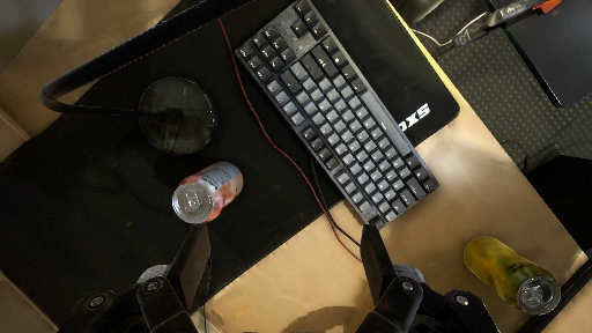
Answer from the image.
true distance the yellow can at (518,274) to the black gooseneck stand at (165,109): 55.2 centimetres
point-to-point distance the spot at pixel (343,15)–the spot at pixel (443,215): 36.1 centimetres
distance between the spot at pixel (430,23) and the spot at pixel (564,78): 81.2 centimetres
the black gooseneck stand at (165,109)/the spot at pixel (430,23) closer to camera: the black gooseneck stand at (165,109)
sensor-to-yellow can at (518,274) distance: 35.8 centimetres
